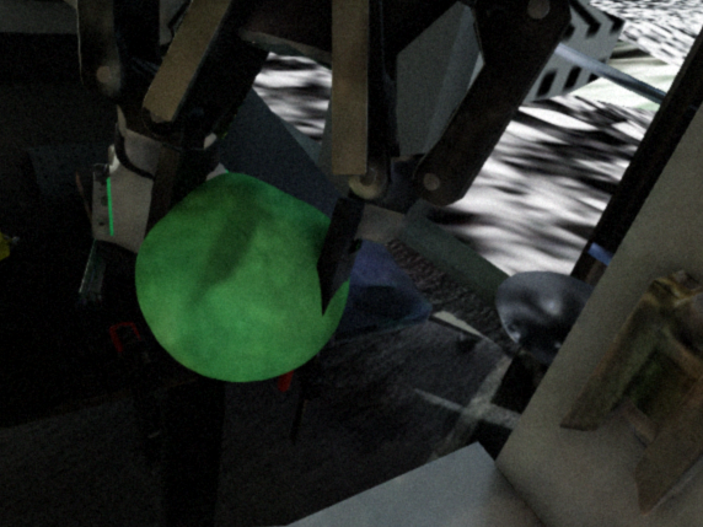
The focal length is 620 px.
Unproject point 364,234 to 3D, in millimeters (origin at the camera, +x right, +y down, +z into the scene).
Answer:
(4, -8, 178)

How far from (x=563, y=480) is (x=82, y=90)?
1.17 m

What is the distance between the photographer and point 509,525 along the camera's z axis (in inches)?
11.12

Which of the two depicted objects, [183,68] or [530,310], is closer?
[183,68]

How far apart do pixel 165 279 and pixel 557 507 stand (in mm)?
209

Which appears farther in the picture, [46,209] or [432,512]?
[46,209]

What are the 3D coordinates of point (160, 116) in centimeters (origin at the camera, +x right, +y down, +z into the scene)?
(-5.2, -4.0, 17.4)

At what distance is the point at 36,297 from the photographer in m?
0.76

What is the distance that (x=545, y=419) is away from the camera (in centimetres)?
27.5

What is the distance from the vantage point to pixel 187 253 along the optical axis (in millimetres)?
171

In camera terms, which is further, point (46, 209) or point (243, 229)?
point (46, 209)

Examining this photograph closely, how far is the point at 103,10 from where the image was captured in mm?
180

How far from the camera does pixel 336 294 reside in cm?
18.8

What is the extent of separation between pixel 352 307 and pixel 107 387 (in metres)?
0.33

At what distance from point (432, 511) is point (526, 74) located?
0.669 feet

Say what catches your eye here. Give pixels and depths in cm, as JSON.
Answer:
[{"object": "green toy", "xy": [247, 286], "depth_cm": 16.8}]

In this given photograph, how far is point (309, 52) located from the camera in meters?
0.17

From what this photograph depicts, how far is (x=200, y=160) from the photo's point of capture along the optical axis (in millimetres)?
198
